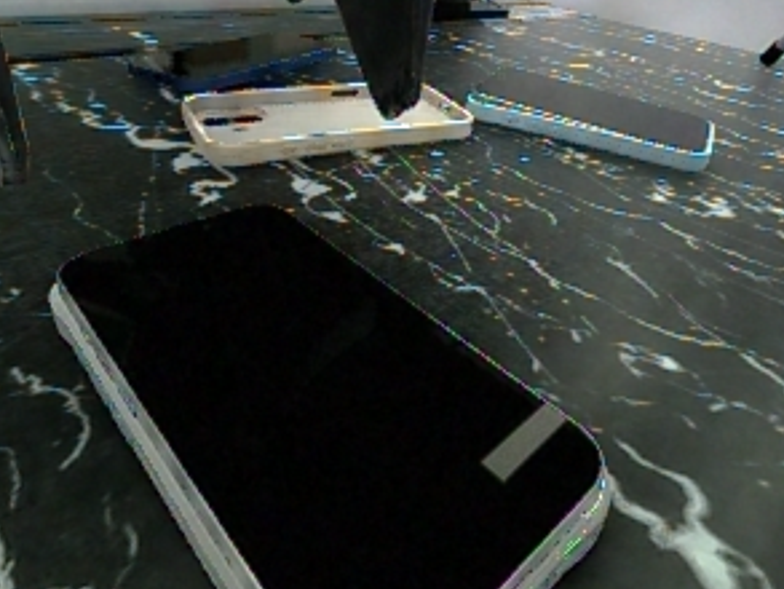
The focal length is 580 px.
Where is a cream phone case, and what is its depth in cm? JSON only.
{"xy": [314, 111], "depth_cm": 34.1}
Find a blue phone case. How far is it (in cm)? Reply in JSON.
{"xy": [678, 156], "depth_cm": 32.5}
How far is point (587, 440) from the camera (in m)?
0.126
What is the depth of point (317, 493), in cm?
10.9
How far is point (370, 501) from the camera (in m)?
0.109
